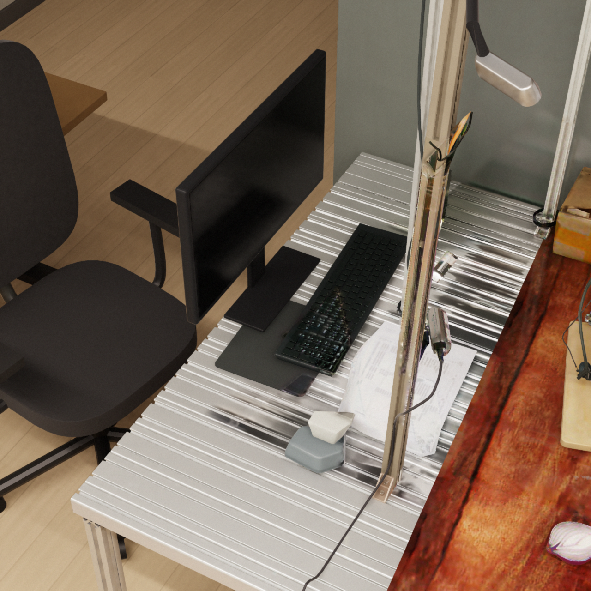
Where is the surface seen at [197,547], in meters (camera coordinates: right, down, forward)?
(-0.170, 0.439, 1.956)

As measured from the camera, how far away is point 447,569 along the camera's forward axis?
6.270ft

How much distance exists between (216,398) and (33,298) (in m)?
0.805

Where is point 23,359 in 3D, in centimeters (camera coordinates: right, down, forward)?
(-57.2, 13.4, 235.4)

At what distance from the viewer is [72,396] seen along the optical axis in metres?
2.558

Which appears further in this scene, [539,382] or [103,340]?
[103,340]

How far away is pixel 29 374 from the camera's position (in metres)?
2.607

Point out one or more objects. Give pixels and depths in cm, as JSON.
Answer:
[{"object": "black keyboard", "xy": [304, 348], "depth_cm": 226.6}, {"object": "purple onion", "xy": [573, 551], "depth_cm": 189.1}, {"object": "mouse mat", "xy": [249, 344], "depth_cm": 230.0}]

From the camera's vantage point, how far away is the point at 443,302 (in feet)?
7.864

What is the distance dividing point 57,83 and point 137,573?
52.05 inches

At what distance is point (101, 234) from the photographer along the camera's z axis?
3.725 meters

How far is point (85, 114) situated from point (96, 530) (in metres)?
1.300

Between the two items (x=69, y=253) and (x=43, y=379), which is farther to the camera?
(x=69, y=253)

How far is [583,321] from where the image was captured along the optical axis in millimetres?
2353

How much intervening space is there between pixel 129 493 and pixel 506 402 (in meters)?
0.744

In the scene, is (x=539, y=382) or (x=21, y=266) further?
(x=21, y=266)

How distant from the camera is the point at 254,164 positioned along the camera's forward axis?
2.172 meters

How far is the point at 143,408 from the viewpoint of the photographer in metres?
3.165
